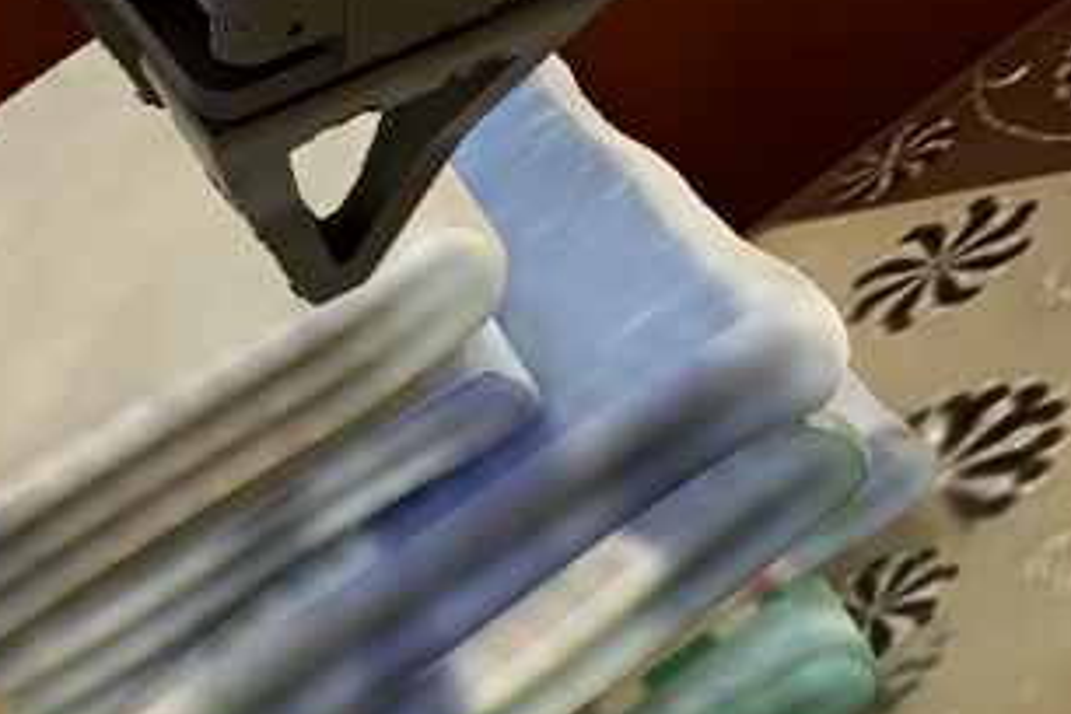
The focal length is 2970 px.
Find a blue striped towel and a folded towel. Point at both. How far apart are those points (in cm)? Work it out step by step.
Blue striped towel: pixel (712, 330), depth ≈ 59.2 cm
Folded towel: pixel (446, 705), depth ≈ 59.7 cm
Offset in the image plane ≈ 9.2 cm
Depth offset = 59.7 - 59.2 = 0.5 cm
Straight-line distance = sqrt(offset in the image plane^2 + depth offset^2) = sqrt(9.2^2 + 0.5^2) = 9.2 cm
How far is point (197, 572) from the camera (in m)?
0.598
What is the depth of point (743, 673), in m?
0.604
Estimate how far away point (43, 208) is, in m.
0.693
